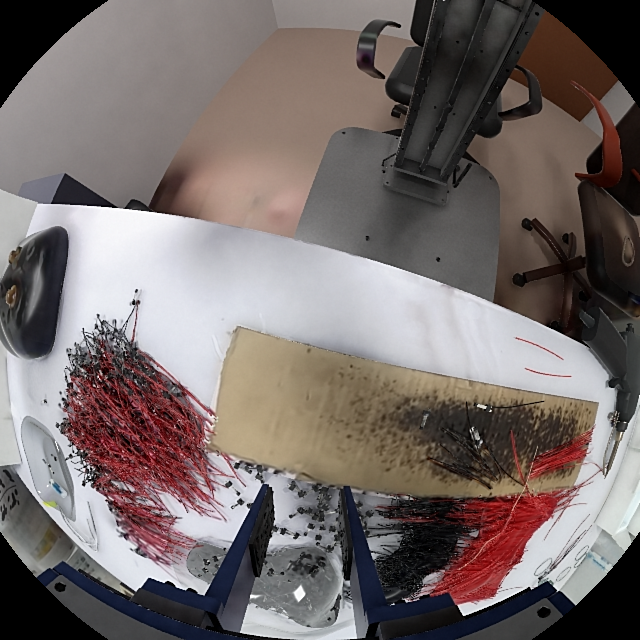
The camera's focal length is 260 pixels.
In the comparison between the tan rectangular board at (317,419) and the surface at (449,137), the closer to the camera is the tan rectangular board at (317,419).
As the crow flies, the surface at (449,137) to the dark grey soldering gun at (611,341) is 19.5in.
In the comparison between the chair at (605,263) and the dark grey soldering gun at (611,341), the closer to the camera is the dark grey soldering gun.
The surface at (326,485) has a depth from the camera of 7.5in.
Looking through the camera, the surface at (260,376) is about 7.9in away.
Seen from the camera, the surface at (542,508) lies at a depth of 6.4in.
